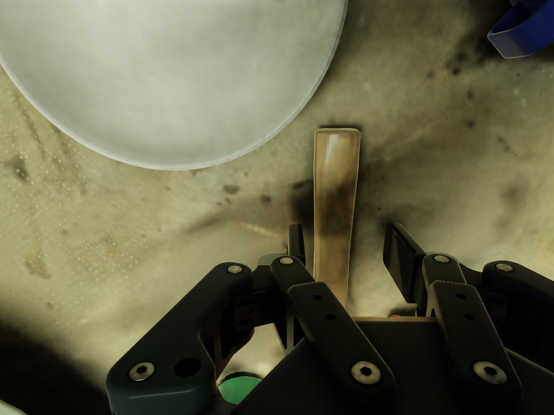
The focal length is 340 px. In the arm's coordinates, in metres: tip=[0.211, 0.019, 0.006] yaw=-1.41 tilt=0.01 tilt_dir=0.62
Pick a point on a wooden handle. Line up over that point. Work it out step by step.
Wooden handle: pixel (334, 155)
Going straight down, the gripper lands at: (336, 225)
Error right in the image: about -0.004 m
Error up in the image: about 0.039 m
Image right, in the arm's axes = (cos(yaw), sin(yaw)) = (cos(-1.41), sin(-1.41)) = (0.160, -0.987)
Image up, in the arm's axes = (-sin(yaw), cos(yaw)) = (0.987, 0.160)
Move = error right * image right + error up * image up = -0.004 * (0.160, -0.987) + 0.039 * (0.987, 0.160) = (0.038, 0.010) m
Goal = tip + move = (0.211, 0.019) + (0.038, 0.010) = (0.249, 0.029) m
Length of the move = sqrt(0.038^2 + 0.010^2) = 0.039 m
Lined up to begin with (within 0.02 m)? 0.039 >= 0.02, so no
